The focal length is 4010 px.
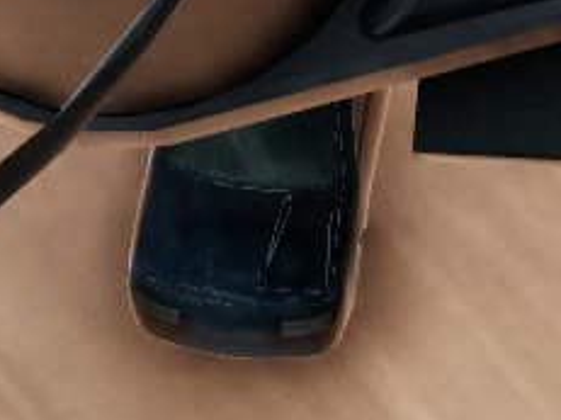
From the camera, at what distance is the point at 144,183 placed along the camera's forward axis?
0.488 metres

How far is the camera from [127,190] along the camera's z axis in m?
0.505

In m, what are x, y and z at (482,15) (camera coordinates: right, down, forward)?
(0.020, -0.019, 0.389)

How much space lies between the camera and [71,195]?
50.4 centimetres

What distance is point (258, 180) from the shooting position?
1.585 ft

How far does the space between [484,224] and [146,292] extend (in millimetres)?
47

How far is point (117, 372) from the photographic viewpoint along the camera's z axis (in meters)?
0.490

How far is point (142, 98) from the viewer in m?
0.385

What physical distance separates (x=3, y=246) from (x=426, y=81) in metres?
0.108

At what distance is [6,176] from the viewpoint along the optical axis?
1.016 feet

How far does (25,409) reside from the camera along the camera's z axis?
1.600 ft

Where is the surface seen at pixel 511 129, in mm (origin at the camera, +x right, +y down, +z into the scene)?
(23, -8, 404)

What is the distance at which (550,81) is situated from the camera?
40.5 centimetres

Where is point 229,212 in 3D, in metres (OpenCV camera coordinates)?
(-0.006, 0.000, 0.481)

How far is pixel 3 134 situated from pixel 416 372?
63mm
